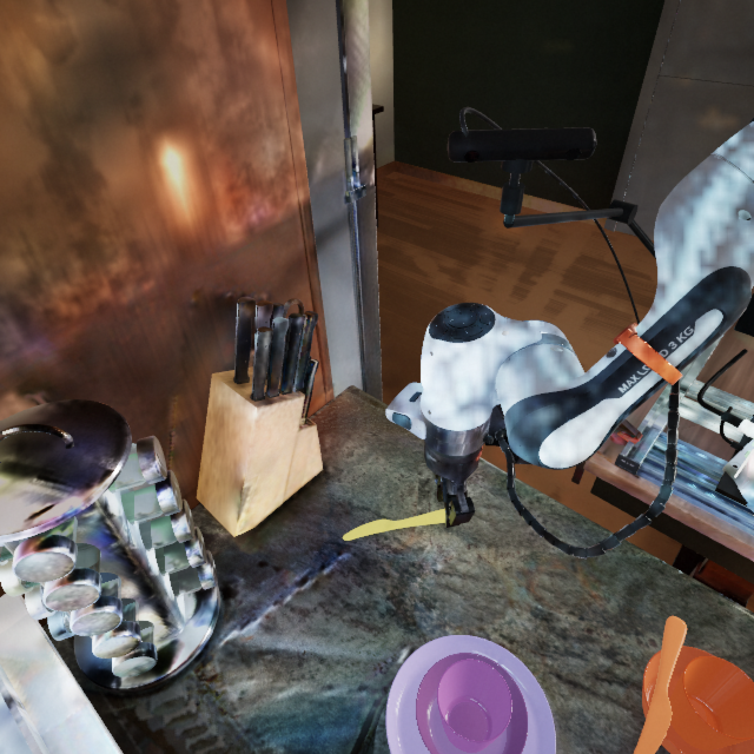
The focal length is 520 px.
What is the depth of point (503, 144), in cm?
61.5
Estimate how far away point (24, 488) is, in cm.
45.0
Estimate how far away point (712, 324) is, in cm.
45.9
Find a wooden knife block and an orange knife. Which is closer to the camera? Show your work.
Wooden knife block: at (262, 445), depth ≈ 72.2 cm
Orange knife: at (669, 649), depth ≈ 59.6 cm
Comparison: 59.6 < 72.2
Closer: orange knife
